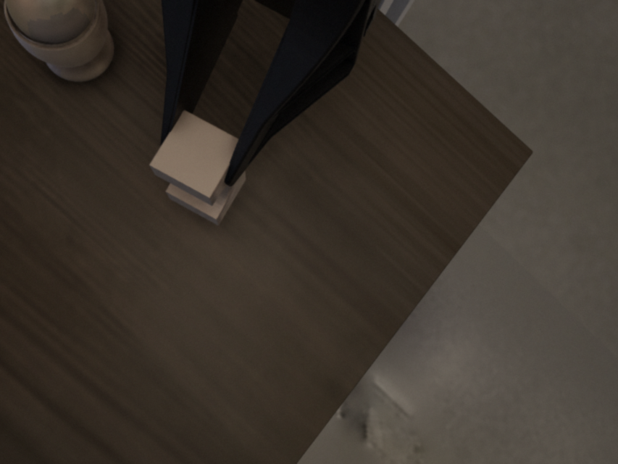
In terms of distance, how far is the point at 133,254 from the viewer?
1.159 ft

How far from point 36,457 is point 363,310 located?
0.671 feet

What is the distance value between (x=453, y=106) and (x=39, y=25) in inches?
9.58

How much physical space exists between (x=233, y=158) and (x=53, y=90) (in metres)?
0.16

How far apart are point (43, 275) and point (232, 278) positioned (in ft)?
0.36

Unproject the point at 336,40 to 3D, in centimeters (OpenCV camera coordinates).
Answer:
(0.9, -6.4, 20.4)

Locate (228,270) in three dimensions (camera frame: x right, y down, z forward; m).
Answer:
(-0.048, 0.023, 0.360)

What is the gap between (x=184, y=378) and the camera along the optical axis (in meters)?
0.35

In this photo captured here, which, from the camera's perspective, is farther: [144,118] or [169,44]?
[144,118]

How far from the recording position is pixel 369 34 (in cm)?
38.4

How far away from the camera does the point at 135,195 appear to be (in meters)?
0.36

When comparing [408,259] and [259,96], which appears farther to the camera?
[408,259]

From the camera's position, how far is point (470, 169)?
386mm

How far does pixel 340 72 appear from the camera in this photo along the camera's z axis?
10.68 inches

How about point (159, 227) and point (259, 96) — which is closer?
point (259, 96)

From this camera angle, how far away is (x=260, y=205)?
0.37 meters

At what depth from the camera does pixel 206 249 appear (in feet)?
1.18
